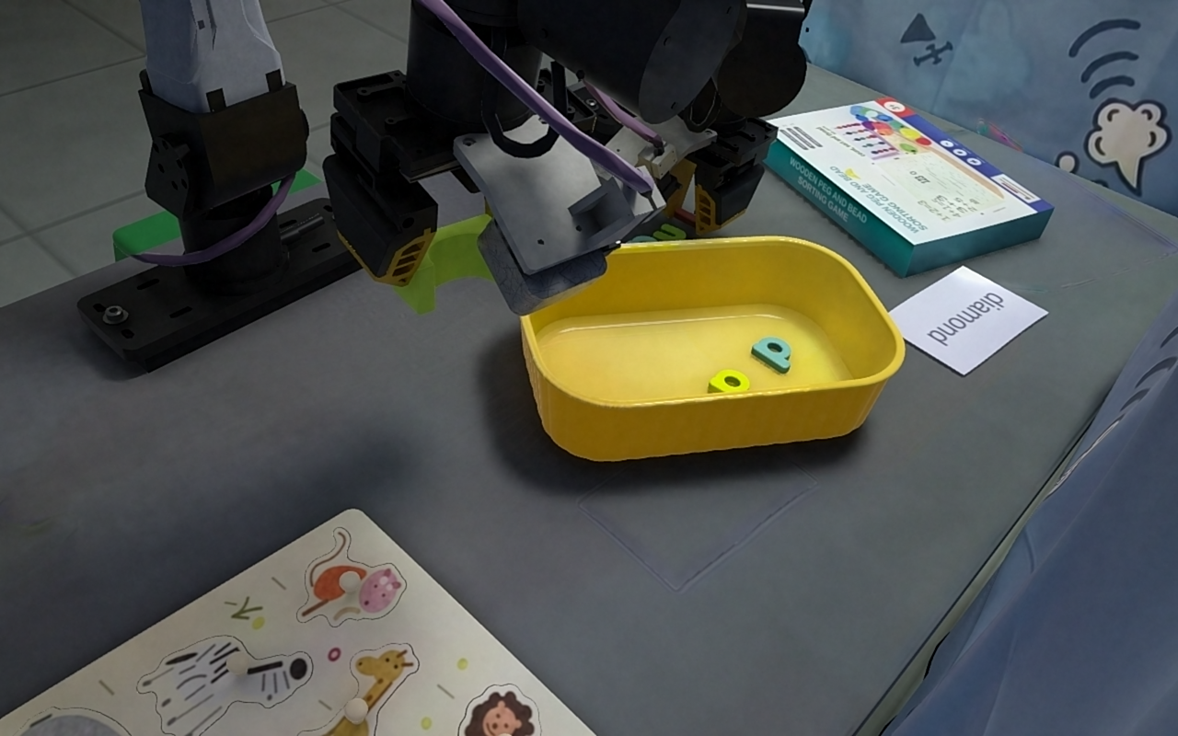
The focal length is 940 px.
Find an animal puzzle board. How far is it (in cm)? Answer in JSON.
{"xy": [107, 684], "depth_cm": 43.9}
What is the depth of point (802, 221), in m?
0.809
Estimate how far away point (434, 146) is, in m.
0.401
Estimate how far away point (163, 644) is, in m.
0.457
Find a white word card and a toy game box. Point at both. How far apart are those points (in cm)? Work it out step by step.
White word card: at (966, 316), depth ≈ 72.4 cm
Toy game box: at (847, 168), depth ≈ 81.8 cm
Difference in the image plane ≈ 15.0 cm
Depth difference = 81.8 - 72.4 = 9.4 cm
Straight-line distance = sqrt(difference in the image plane^2 + depth difference^2) = sqrt(15.0^2 + 9.4^2) = 17.7 cm
